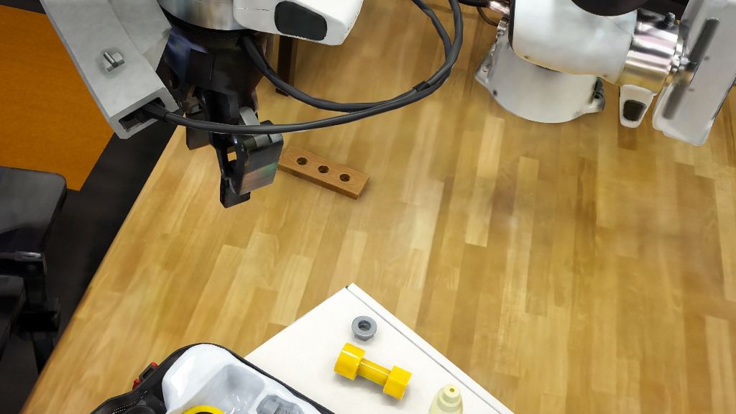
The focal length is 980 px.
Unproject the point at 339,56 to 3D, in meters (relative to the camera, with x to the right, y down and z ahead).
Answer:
(-0.042, -0.221, 1.436)

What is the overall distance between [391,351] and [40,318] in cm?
42.6

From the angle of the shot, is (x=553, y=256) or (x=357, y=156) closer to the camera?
(x=553, y=256)

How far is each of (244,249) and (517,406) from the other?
0.360 meters

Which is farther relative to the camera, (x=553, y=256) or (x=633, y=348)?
(x=553, y=256)

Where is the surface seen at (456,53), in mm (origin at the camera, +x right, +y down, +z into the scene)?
(52, -91, 579)

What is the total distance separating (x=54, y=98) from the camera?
238.6 centimetres

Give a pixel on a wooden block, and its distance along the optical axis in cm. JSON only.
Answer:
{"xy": [342, 171], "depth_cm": 124.3}

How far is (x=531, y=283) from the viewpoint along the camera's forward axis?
3.808 feet

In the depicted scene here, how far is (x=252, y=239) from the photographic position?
115.5 centimetres

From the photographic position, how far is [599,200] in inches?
50.42

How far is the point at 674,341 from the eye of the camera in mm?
1124

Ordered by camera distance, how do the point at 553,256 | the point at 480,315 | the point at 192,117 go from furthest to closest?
the point at 553,256
the point at 480,315
the point at 192,117

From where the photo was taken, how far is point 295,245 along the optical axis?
3.795 feet

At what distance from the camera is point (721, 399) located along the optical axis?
1072 millimetres

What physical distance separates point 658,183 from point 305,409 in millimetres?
710

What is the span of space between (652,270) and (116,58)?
2.756 ft

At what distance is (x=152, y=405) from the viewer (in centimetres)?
81.2
